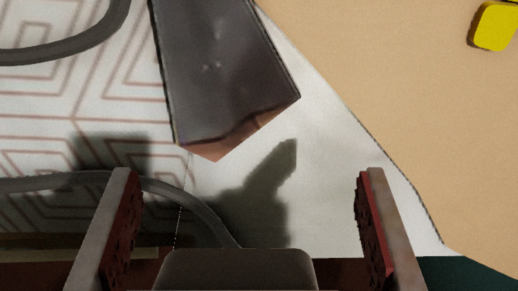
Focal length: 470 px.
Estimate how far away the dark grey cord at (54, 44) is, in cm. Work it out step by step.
Physical size ≈ 4.9 cm
Opposite edges: (6, 66), (128, 12)
Apparent size = √((128 − 6)² + (66 − 12)²) = 133 px
Depth = focal length × physical size ÷ apparent size = 470 × 4.9 ÷ 133 = 17.3 cm
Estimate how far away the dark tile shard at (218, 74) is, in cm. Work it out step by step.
Physical size ≈ 4.7 cm
Opposite edges: (165, 84), (285, 63)
Apparent size = √((285 − 165)² + (84 − 63)²) = 122 px
Depth = focal length × physical size ÷ apparent size = 470 × 4.7 ÷ 122 = 18.1 cm
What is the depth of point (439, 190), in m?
0.238
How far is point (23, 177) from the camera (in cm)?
20.6
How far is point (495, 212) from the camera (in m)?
0.253
